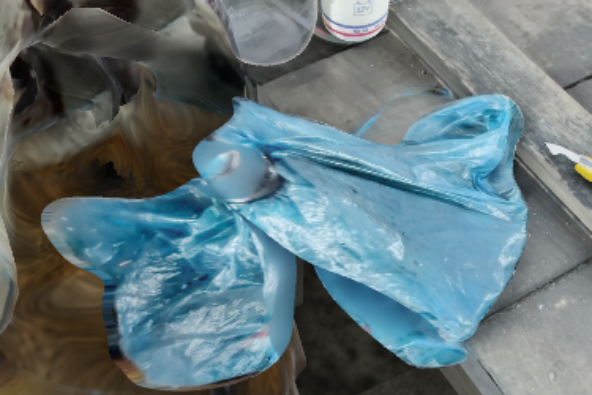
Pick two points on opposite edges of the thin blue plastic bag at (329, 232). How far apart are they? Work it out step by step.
Physical span ~ 34.4 cm
Opposite edges: (63, 257), (528, 214)
Apparent span = sqrt((528 - 63)**2 + (257 - 214)**2) = 467 px
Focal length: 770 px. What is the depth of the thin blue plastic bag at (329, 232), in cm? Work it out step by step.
Depth = focal length * physical span / apparent span = 770 * 34.4 / 467 = 56.7 cm
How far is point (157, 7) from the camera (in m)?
0.609
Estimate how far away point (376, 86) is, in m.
0.681
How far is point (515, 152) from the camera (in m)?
0.631
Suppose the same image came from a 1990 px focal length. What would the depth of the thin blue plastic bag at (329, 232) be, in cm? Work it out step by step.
Depth = focal length * physical span / apparent span = 1990 * 34.4 / 467 = 146.6 cm
